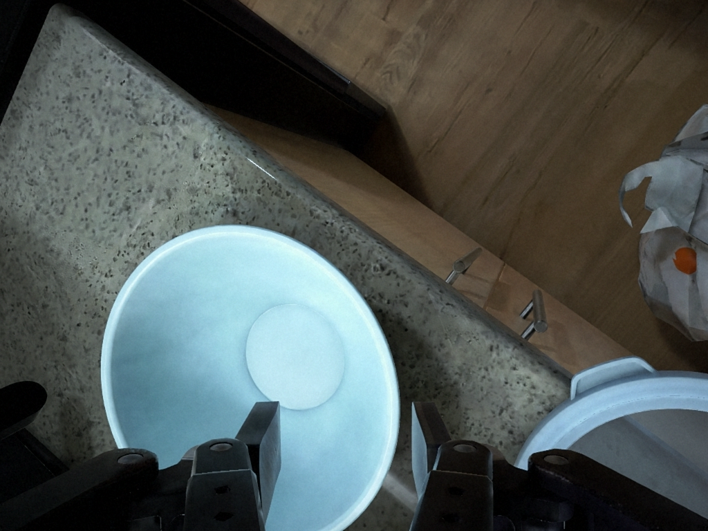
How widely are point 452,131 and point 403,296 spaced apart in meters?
0.903

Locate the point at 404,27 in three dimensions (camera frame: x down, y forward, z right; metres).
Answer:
(-0.531, 1.177, 0.112)

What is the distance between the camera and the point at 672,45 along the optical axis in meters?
1.022

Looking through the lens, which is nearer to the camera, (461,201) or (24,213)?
(24,213)

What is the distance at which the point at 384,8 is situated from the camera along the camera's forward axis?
118.6cm

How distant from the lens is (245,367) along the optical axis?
0.375 meters

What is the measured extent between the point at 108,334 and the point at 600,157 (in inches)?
40.83

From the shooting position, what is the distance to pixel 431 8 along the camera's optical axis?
1.155 meters

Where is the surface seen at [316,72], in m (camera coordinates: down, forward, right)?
(-0.298, 0.818, -0.058)

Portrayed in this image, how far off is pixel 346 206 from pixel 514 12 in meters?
0.770

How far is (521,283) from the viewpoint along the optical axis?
919 mm

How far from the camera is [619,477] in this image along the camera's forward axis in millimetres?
103

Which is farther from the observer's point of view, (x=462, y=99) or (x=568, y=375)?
(x=462, y=99)

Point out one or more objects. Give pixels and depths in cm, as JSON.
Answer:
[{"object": "long black panel", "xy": [228, 10], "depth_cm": 57.4}]

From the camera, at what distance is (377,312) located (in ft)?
1.136

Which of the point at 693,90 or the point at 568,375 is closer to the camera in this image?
the point at 568,375

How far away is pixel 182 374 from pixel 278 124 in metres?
0.552

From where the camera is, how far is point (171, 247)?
0.295 meters
